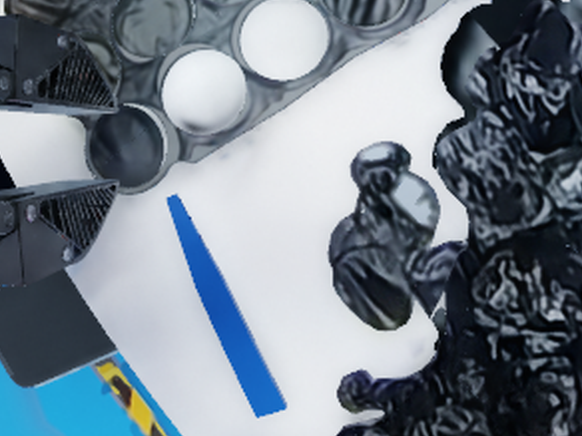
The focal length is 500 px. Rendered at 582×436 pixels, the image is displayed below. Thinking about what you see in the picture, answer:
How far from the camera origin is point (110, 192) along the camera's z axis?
0.181 metres

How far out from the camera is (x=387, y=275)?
0.211 meters

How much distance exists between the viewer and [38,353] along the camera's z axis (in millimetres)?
799

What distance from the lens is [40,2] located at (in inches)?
8.17

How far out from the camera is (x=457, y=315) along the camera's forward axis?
0.701 ft

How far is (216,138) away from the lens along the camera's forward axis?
20.8 centimetres

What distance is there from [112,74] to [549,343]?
0.227 metres

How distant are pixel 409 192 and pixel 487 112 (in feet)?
0.159

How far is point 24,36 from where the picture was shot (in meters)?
0.117

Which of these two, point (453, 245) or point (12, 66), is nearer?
point (12, 66)

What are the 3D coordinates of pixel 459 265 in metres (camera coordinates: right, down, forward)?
(0.073, 0.021, 0.211)

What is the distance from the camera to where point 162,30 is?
0.672 feet

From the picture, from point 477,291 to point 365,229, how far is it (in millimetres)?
57

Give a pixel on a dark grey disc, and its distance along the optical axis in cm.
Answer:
(158, 10), 20.4 cm

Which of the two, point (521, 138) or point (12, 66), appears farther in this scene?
point (521, 138)

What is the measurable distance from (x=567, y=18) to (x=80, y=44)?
0.665 ft

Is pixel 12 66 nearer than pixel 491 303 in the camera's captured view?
Yes

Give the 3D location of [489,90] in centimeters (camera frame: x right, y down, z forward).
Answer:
(8.5, -5.3, 19.9)
